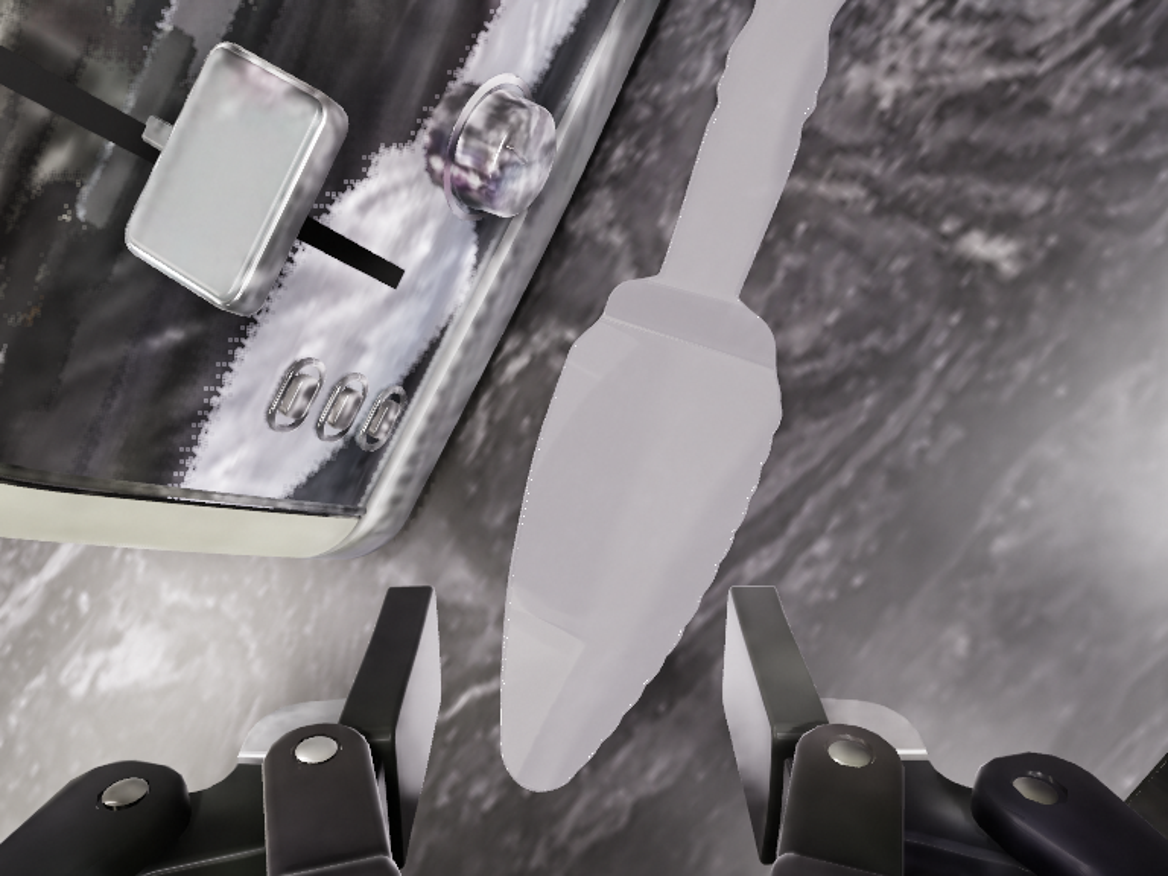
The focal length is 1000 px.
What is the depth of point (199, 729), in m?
0.29
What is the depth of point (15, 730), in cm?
30.9
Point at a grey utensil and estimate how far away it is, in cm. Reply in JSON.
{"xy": [707, 422], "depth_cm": 25.4}
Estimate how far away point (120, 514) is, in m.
0.18
